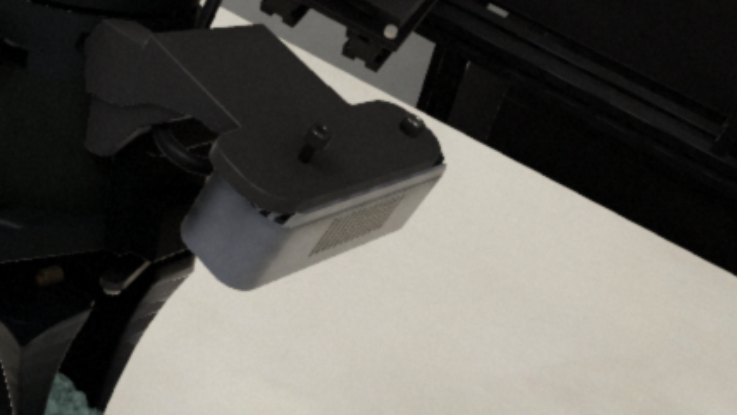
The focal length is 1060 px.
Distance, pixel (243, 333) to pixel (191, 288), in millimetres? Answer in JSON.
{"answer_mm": 44}
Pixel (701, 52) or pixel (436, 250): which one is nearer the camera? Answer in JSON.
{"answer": "pixel (436, 250)"}
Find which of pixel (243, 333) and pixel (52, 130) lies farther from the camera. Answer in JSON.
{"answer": "pixel (243, 333)"}
